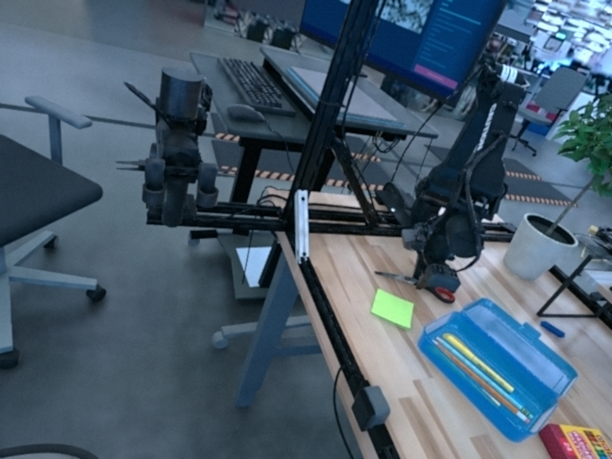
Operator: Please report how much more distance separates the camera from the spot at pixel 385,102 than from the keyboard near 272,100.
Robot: 25.2 cm
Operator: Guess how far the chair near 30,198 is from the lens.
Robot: 119.3 cm
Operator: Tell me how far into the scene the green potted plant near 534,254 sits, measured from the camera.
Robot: 97.1 cm
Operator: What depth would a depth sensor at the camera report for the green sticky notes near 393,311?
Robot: 76.3 cm
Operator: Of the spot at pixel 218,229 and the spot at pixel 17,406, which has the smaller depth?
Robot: the spot at pixel 17,406
